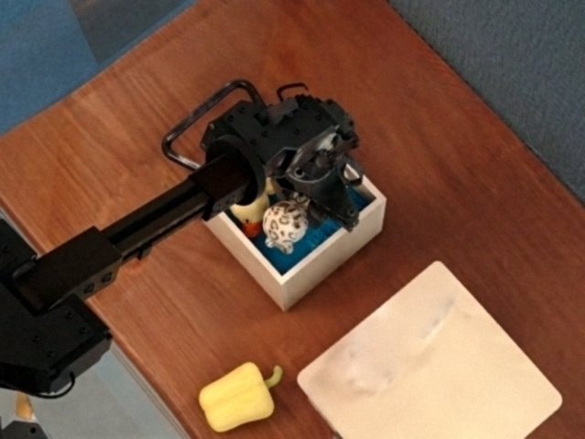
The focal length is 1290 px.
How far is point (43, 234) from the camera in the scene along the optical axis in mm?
1151

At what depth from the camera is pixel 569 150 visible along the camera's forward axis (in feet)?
3.646

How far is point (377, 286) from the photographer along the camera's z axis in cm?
113.2

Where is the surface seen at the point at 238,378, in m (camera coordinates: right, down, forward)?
(-0.045, 0.131, 1.067)

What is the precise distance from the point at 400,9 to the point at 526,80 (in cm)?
17.6

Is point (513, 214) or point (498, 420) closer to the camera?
point (498, 420)

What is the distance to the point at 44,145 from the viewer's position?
1177 millimetres

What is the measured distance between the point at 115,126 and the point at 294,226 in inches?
9.36

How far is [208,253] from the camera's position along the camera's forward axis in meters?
1.143

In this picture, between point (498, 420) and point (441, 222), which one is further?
point (441, 222)

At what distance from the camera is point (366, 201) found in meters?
1.089

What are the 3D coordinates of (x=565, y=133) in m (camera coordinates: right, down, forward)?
(0.232, -0.073, 1.094)

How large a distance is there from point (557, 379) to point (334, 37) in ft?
1.228

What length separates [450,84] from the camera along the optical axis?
1191 millimetres

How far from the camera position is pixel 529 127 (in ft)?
3.766

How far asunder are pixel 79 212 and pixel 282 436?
0.272 metres

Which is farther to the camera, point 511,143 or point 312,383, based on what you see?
point 511,143
